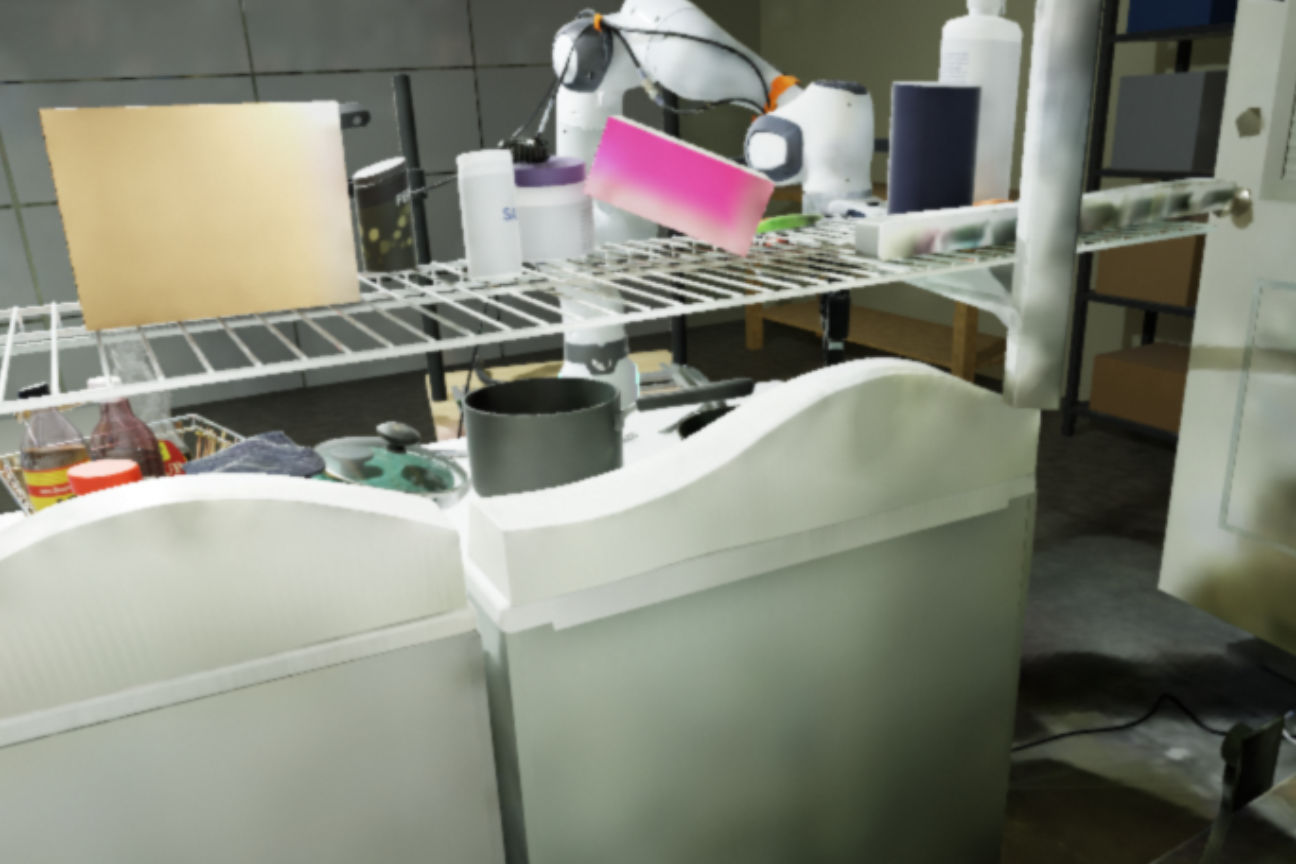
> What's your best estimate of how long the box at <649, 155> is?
14.6 cm.
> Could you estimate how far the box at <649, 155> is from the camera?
83.5 cm.
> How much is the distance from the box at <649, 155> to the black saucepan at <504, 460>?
42.2 cm.
